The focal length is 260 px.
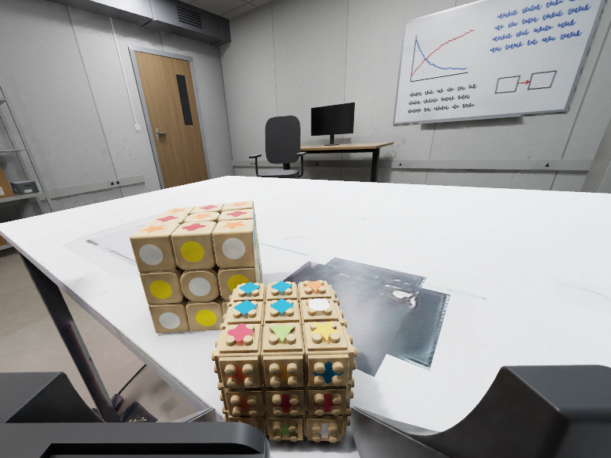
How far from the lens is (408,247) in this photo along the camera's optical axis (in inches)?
14.62

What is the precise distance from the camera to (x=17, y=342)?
1125 mm

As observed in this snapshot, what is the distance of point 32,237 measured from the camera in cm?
43.8

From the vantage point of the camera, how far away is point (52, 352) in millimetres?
1075

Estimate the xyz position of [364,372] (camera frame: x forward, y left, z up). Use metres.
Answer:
(0.174, -0.038, -0.097)

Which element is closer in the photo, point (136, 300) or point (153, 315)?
point (153, 315)

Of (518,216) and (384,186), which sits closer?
(518,216)

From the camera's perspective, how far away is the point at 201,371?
168mm

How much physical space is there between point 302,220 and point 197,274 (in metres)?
0.323

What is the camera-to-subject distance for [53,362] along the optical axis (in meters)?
1.024

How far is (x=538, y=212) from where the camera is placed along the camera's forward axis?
1.668 feet

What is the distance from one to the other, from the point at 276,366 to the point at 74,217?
0.713 meters

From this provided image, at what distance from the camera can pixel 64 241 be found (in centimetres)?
41.2

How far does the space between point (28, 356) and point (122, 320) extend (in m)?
1.535

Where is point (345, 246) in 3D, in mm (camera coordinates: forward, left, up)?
(379, -51, -28)

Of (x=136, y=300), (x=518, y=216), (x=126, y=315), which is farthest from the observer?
(x=518, y=216)

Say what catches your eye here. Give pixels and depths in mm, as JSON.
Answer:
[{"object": "bigger cube", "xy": [181, 264], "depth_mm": 184}]

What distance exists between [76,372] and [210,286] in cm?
136.4
